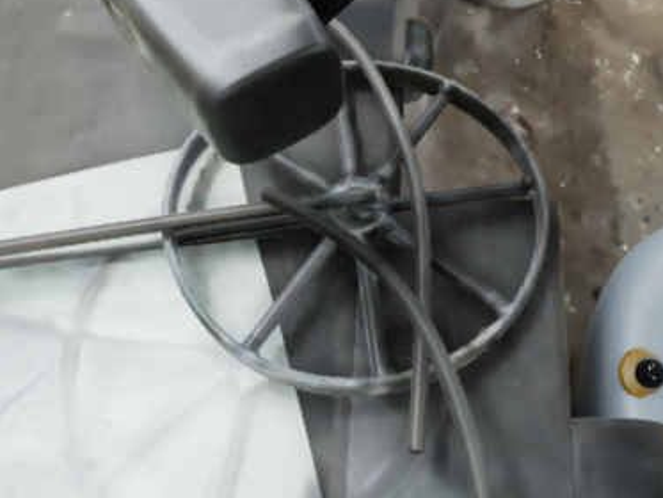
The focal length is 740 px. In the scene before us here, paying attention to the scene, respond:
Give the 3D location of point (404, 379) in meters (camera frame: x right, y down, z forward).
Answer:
(0.027, 0.048, 0.273)

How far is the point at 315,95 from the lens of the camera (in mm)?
201

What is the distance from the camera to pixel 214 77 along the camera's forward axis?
0.186 m

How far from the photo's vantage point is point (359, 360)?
11.80 inches

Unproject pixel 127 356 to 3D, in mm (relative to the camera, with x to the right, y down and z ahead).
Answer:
(-82, 44, 313)

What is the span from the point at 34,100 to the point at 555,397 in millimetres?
278

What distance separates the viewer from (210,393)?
30.2 centimetres

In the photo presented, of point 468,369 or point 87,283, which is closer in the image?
point 468,369

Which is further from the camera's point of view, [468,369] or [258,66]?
[468,369]

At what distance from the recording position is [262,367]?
0.919 feet

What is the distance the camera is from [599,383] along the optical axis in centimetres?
95.2

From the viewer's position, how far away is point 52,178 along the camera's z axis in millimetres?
351

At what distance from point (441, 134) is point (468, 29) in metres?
0.263

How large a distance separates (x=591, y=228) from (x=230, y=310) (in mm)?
1101

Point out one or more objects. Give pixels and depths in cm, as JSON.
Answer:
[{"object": "curved grey rod", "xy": [431, 347], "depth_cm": 23.7}, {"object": "metal wheel", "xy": [262, 217], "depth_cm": 30.6}, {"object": "curved metal rod", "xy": [418, 207], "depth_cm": 29.9}]

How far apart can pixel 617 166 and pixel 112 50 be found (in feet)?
3.777

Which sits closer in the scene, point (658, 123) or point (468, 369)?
point (468, 369)

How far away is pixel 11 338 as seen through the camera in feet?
1.056
